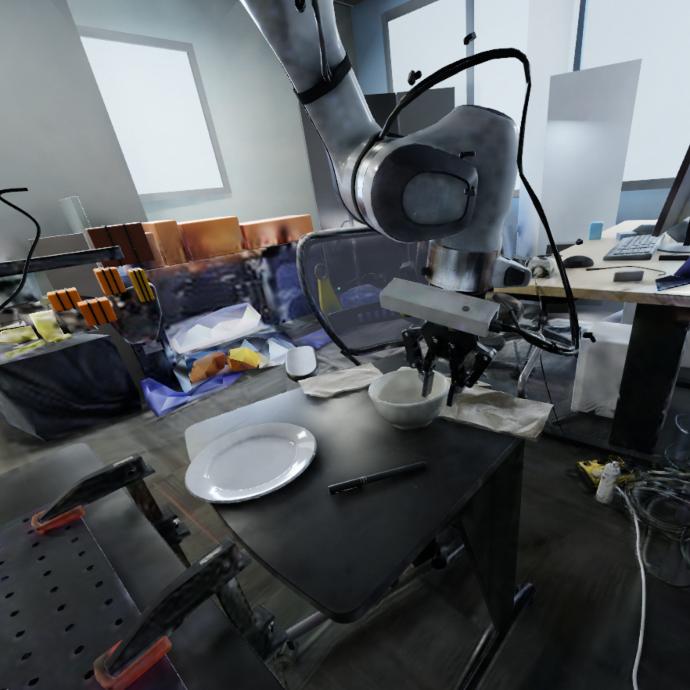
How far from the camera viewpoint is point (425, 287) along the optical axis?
18.29 inches

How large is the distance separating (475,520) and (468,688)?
1.526 feet

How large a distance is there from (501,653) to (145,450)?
74.61 inches

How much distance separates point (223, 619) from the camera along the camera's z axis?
0.281 meters

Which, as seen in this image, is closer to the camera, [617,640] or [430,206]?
[430,206]

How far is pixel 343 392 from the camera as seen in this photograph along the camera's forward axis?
2.556ft

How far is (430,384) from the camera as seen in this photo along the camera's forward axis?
23.26 inches

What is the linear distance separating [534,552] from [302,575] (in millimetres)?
1040

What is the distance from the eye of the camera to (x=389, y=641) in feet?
3.050

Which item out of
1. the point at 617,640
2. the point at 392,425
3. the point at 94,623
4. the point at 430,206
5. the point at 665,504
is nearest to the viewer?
the point at 94,623

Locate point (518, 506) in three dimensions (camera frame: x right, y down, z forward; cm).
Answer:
(34.7, 32.5, 70.0)

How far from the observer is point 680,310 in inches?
46.62

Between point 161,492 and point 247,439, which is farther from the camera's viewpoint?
point 161,492

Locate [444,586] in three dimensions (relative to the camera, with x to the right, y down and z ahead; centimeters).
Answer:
(30.2, 72.9, 104.6)

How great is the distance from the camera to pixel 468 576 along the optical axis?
105.8 centimetres

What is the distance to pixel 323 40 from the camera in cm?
36.2

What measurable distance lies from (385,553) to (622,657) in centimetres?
90.7
